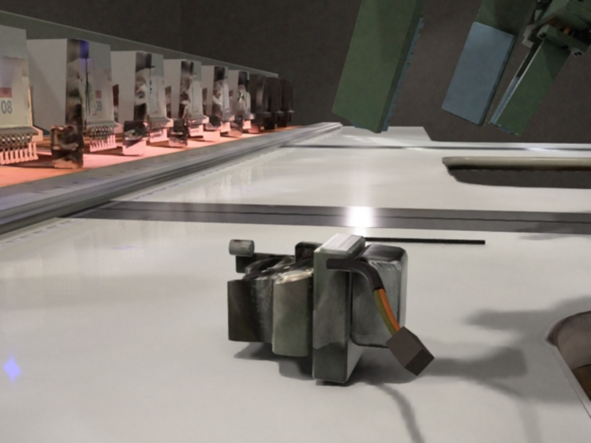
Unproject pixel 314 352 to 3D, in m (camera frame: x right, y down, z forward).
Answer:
(0.009, 0.059, 0.300)

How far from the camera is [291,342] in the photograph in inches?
11.95

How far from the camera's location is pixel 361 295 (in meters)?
0.293

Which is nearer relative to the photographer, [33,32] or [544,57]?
[544,57]

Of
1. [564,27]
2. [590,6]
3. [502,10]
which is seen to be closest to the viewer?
[502,10]

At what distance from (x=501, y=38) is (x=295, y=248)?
5.63 inches

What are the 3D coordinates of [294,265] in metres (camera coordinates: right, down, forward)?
(0.000, 0.021, 0.328)

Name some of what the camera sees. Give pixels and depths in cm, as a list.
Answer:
- black hex key (406,240): 61.3 cm

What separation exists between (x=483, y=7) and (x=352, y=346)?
178 mm

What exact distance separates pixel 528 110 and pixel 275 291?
359mm

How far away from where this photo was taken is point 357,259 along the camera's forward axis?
29.4cm

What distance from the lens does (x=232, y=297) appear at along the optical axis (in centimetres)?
32.6

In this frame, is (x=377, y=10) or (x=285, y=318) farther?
(x=285, y=318)

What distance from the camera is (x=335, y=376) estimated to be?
300 mm

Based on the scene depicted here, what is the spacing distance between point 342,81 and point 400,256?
0.280 feet

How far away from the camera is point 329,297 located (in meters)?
0.294

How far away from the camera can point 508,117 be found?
57.1cm

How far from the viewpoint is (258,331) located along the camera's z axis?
0.327 m
